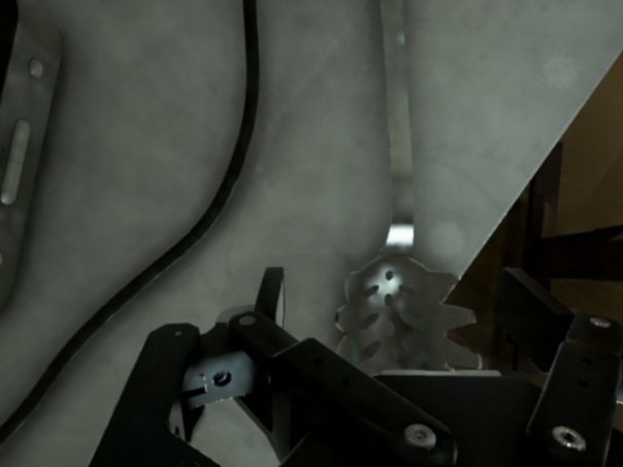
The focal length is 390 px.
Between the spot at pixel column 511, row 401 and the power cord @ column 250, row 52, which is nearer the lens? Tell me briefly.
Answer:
Going with the spot at pixel column 511, row 401.
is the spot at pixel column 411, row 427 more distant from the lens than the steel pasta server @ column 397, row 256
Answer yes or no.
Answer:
no
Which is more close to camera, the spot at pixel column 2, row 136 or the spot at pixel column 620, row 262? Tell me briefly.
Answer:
The spot at pixel column 2, row 136 is nearer the lens.
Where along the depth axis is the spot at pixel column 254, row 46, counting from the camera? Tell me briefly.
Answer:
The spot at pixel column 254, row 46 sits about 18.3 centimetres away.
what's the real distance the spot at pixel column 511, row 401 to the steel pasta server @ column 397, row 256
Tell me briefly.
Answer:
About 9.9 centimetres, straight-line.
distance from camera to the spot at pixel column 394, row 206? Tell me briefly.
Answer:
It's 17.1 centimetres away.
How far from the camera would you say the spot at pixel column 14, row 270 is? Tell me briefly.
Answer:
The depth is 18.9 centimetres.
